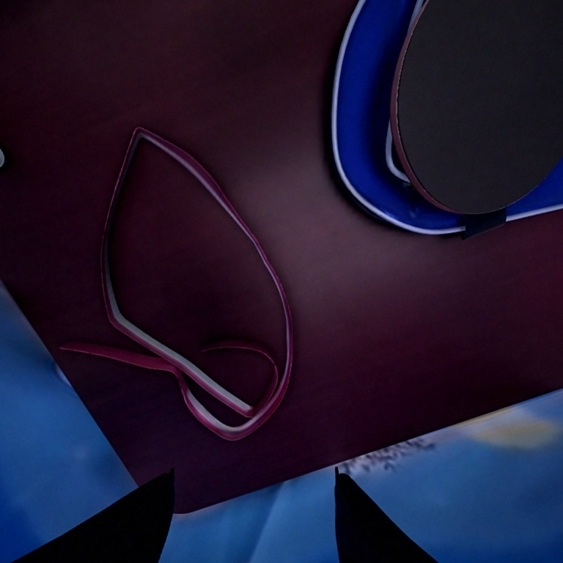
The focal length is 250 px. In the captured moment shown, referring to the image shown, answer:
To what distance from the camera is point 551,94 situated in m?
0.176

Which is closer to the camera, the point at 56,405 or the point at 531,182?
the point at 531,182

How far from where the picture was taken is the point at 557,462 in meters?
0.208

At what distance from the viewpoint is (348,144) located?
0.203 metres

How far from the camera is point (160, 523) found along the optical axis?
7.3 centimetres

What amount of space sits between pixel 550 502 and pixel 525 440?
4.9cm

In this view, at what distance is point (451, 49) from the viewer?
0.157m

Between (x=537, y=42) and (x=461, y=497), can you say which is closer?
(x=537, y=42)

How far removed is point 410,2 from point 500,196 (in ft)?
0.511

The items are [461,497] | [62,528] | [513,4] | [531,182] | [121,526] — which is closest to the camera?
[121,526]

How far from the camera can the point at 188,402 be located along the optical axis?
0.877 ft

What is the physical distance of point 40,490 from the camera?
0.820ft

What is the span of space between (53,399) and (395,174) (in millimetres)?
420

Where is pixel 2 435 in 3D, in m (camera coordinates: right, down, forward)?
(-0.251, 0.139, 0.225)

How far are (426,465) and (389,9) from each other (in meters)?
0.408

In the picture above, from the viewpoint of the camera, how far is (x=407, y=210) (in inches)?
8.25

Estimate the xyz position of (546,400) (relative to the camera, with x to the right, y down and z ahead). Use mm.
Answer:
(295, 133, 278)

